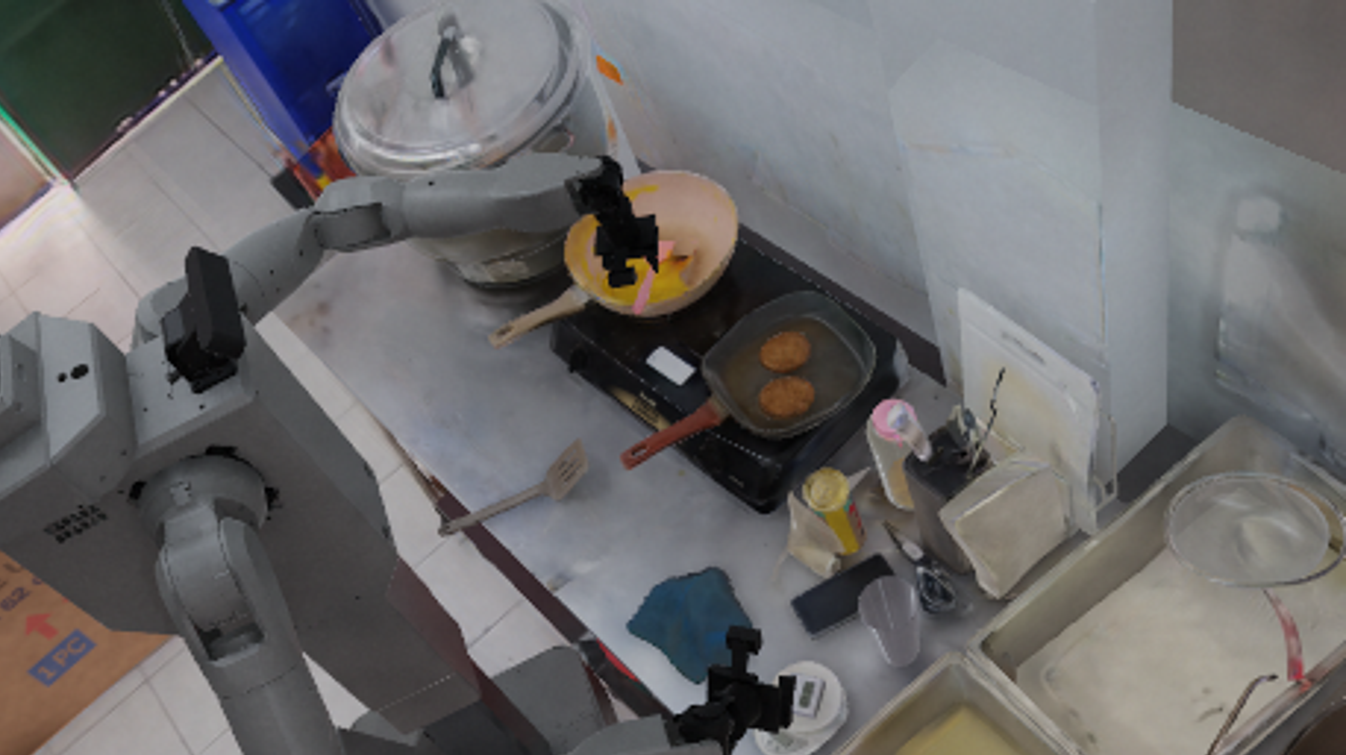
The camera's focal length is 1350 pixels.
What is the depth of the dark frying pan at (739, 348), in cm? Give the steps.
Physical span ~ 43.8 cm
Edge pixels: (623, 464), (857, 324)
Span in the image = sqrt((857 - 623)**2 + (464 - 324)**2) = 273 px
Depth = focal length * physical span / span in the image = 1350 * 43.8 / 273 = 216.6 cm
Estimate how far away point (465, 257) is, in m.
2.550
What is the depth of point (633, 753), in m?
1.633
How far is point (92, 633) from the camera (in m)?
3.402
